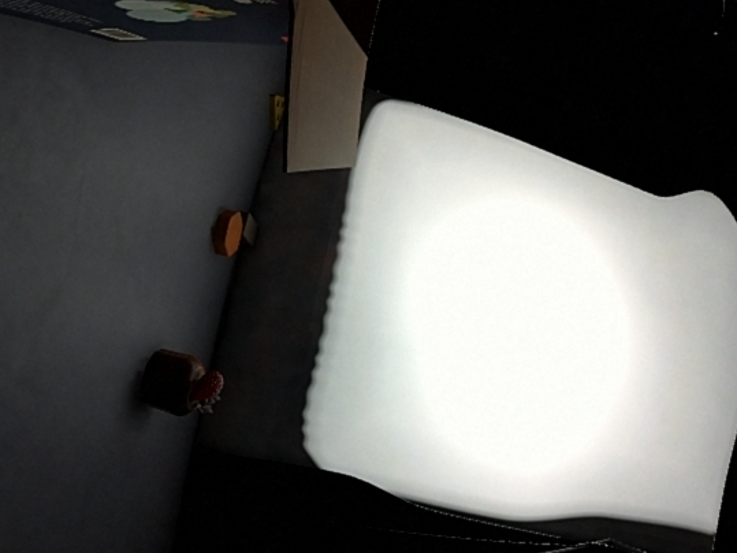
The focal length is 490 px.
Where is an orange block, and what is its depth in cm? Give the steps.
Position in the image: (233, 225)
Endpoints: (222, 255), (232, 210)
Apparent size = sqrt((232 - 222)^2 + (255 - 210)^2) = 46 px
True size ≈ 5.0 cm
Depth = focal length * true size / apparent size = 490 * 5.0 / 46 = 53.3 cm
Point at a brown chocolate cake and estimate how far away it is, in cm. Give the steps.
Position in the image: (182, 382)
Endpoints: (175, 415), (188, 354)
Apparent size = sqrt((188 - 175)^2 + (415 - 354)^2) = 62 px
True size ≈ 5.6 cm
Depth = focal length * true size / apparent size = 490 * 5.6 / 62 = 44.3 cm
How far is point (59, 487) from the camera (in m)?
0.299
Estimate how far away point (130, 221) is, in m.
0.330
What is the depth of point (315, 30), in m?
0.133
